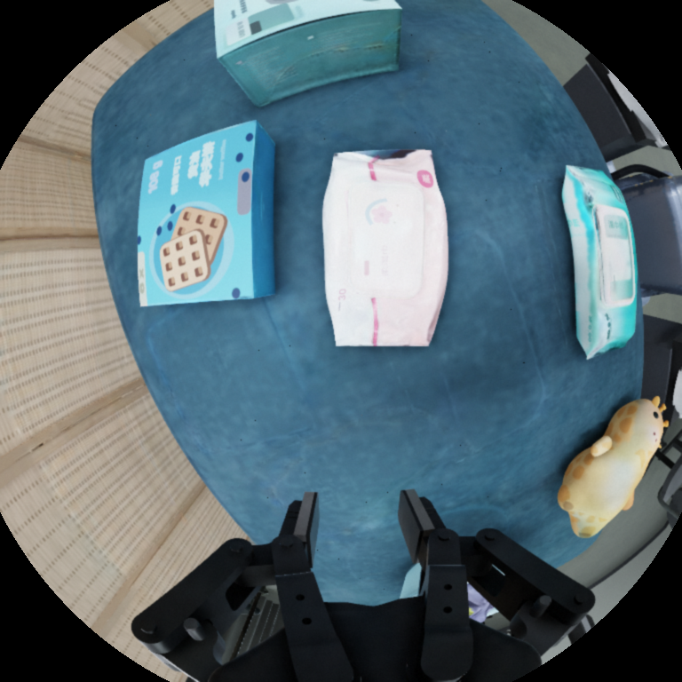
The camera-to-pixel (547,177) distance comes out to 18.1 centimetres.
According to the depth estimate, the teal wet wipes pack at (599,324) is 16.8 centimetres from the camera.
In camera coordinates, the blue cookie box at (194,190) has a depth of 17.8 centimetres.
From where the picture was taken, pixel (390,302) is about 20.9 centimetres away.
